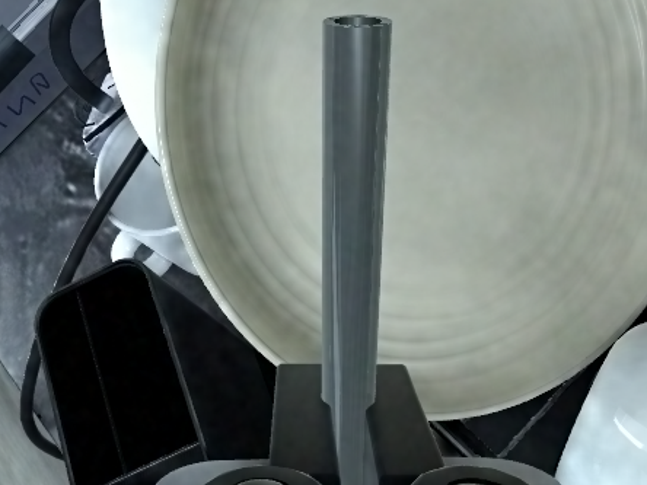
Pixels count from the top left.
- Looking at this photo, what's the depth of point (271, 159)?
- 26.1 centimeters.
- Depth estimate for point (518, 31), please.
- 29.1 centimeters.
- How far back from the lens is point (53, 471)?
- 141.2 centimeters.
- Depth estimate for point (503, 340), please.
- 30.2 centimeters.
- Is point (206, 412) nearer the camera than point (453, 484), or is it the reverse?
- Point (453, 484).
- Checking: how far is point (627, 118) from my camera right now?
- 31.4 centimeters.
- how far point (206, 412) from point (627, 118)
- 21.9 centimeters.
